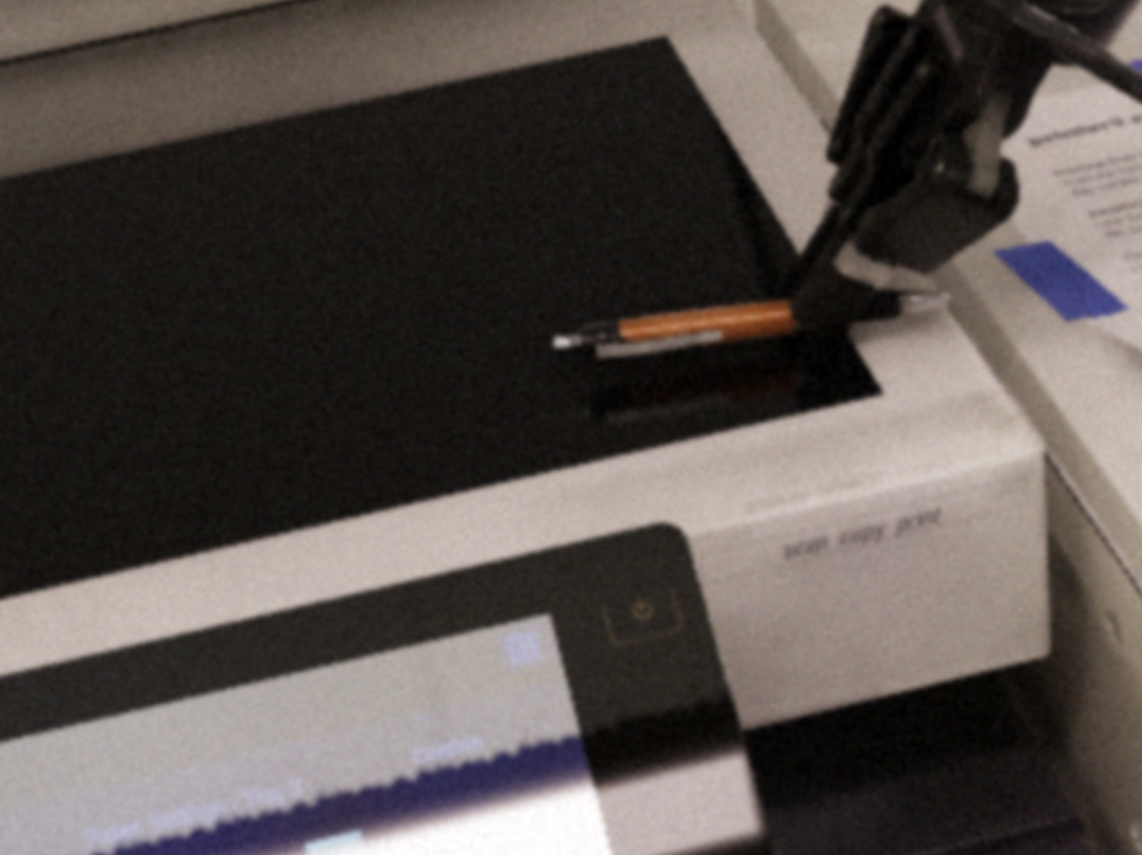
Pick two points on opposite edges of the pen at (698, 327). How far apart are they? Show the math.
Real size ≈ 8.3 cm
Opposite edges: (555, 346), (791, 315)
Size in the image = √((791 - 555)² + (346 - 315)²) = 238 px
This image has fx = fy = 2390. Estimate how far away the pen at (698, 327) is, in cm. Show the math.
Depth = focal length × real size / size in the image = 2390 × 8.3 / 238 = 83.3 cm
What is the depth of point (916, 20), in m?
0.819
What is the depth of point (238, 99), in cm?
108.0
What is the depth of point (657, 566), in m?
0.703
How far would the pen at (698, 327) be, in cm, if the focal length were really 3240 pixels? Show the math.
Depth = focal length × real size / size in the image = 3240 × 8.3 / 238 = 113.0 cm
